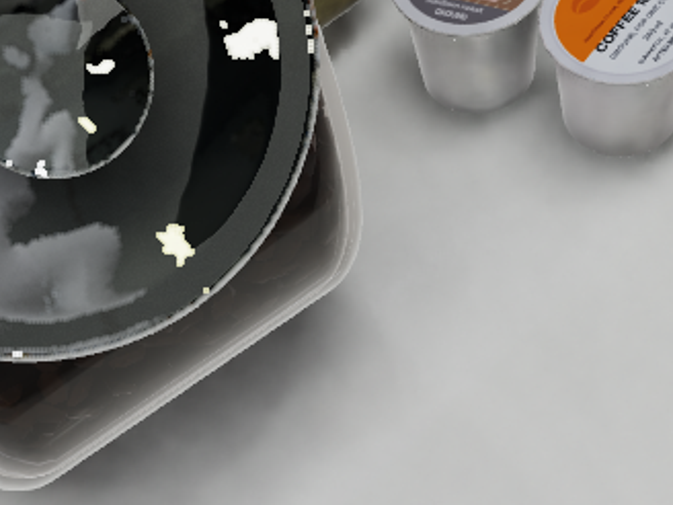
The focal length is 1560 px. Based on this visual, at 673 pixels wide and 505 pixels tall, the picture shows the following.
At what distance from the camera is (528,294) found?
1.542 feet

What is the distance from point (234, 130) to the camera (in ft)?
1.149

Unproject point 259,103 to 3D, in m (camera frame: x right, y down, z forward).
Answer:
(-0.017, -0.033, 0.352)

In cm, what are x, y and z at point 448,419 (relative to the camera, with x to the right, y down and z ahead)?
(3.3, 4.9, 45.1)

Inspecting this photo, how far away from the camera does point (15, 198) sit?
0.335 meters

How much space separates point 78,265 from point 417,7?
0.572ft

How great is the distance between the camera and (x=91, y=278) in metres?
0.345

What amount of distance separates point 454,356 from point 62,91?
0.610 feet

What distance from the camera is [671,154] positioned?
49.1cm

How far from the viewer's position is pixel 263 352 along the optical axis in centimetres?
47.2

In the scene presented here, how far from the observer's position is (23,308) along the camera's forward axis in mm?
342

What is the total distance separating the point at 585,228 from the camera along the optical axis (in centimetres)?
48.0

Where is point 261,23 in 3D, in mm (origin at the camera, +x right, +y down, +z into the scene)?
(-17, -51, 349)

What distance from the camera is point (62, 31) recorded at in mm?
310
